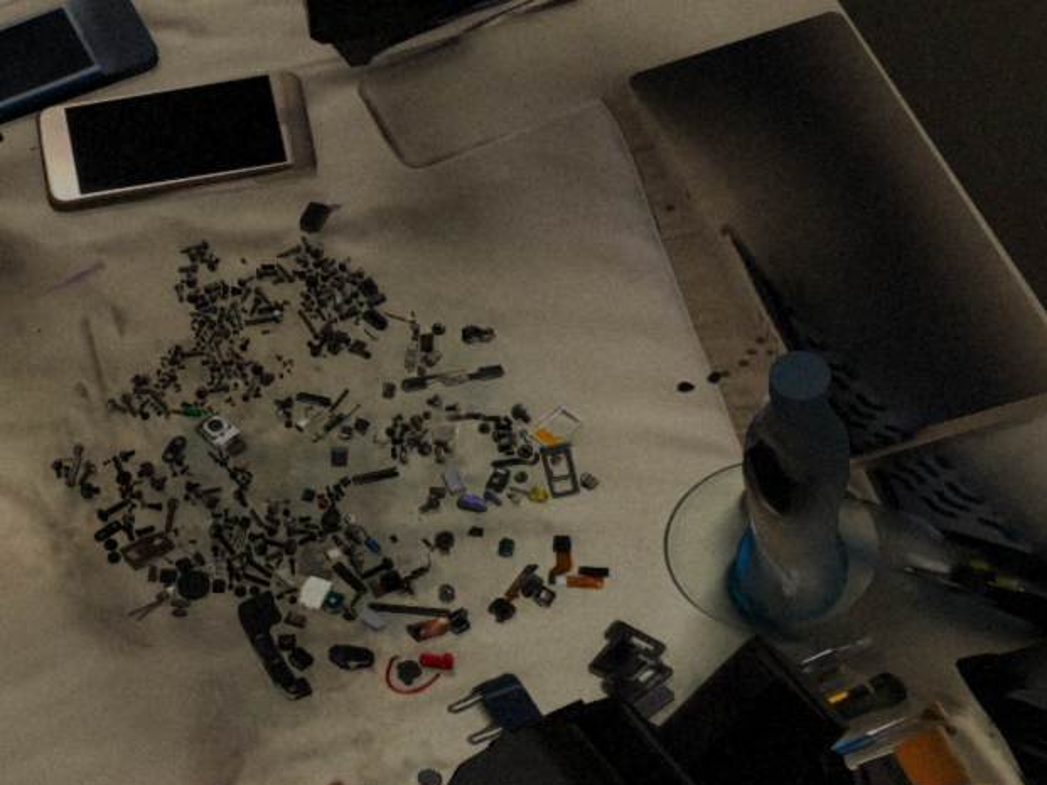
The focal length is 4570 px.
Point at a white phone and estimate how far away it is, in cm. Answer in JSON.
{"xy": [91, 133], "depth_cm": 254.0}
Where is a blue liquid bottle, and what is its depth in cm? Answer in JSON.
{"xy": [811, 563], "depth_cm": 232.0}
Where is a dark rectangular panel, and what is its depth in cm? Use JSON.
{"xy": [860, 236], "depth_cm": 248.2}
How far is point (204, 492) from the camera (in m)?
2.41
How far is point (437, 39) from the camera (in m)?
2.58
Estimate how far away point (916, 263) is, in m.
2.47
